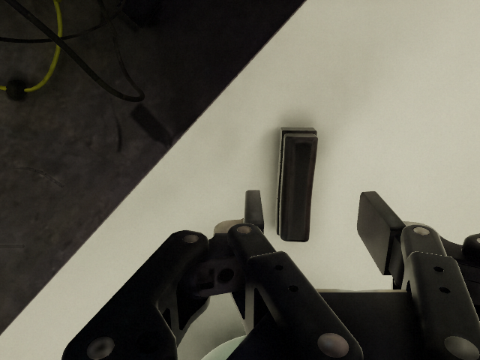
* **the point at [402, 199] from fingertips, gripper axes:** Right 0.068 metres, down 0.017 metres, forward 0.048 metres
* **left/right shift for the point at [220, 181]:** Left 0.046 metres
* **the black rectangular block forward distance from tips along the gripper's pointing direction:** 0.027 metres
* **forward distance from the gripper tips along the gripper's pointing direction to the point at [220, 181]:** 0.048 metres
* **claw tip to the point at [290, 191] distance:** 0.028 metres
